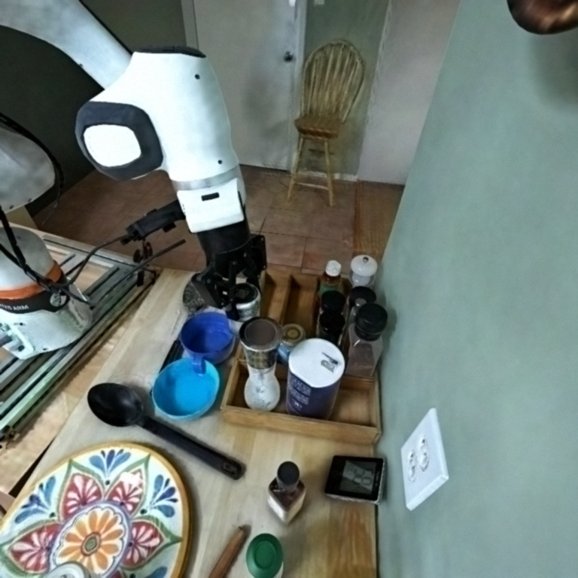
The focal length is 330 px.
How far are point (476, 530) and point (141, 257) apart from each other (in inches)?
35.95

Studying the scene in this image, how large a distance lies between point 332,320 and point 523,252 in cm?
40.2

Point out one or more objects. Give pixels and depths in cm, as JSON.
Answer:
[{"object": "dark blue salt canister", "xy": [320, 381], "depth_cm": 48.6}, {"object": "light blue bowl", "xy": [174, 385], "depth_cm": 63.0}, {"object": "salt grinder", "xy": [266, 397], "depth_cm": 56.7}, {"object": "black spoon", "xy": [119, 414], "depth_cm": 58.9}]

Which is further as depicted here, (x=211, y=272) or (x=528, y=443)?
(x=211, y=272)

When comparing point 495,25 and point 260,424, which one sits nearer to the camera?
point 495,25

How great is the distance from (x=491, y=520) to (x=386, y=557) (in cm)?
28.0

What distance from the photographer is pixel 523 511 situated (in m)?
0.200

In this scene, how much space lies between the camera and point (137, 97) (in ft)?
1.155

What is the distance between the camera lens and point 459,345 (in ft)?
1.035

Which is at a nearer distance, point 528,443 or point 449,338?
point 528,443

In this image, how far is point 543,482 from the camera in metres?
0.187

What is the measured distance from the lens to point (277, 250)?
2.435 m

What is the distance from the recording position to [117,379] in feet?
2.101

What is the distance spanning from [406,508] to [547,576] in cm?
24.2

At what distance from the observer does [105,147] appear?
37.3 cm

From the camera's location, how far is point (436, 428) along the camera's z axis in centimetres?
33.6

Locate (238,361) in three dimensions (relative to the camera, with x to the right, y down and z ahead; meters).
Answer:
(-0.093, 0.135, 0.622)

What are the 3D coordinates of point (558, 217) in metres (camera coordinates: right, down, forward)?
(0.164, -0.043, 0.204)
